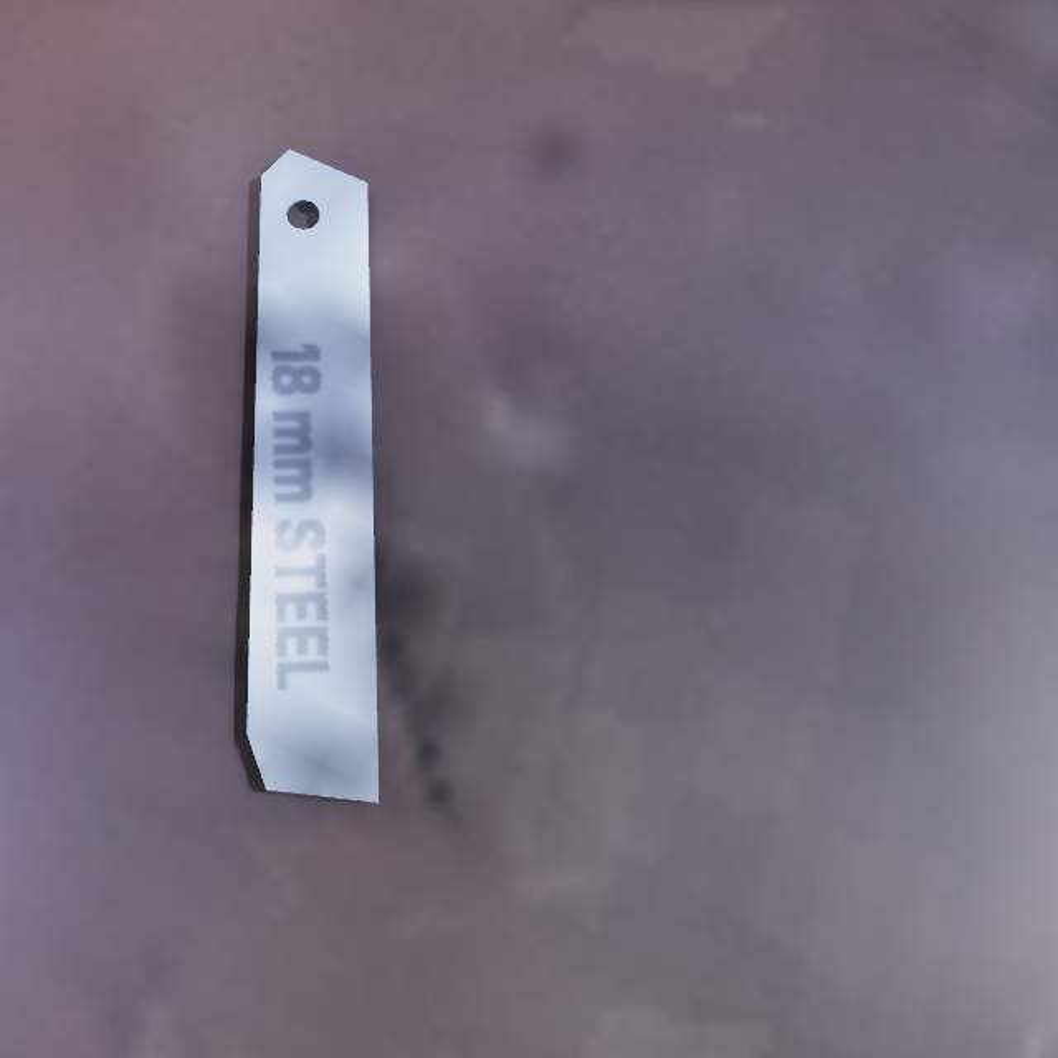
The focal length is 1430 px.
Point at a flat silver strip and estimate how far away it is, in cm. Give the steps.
Pixel: (313, 509)
Endpoints: (312, 158), (312, 795)
Size in the image = 795 - 158 = 637 px
True size ~ 9.4 cm
Distance = focal length * true size / size in the image = 1430 * 9.4 / 637 = 21.1 cm
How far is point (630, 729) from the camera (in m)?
0.20
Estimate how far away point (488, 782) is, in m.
0.19
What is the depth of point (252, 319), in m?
0.21
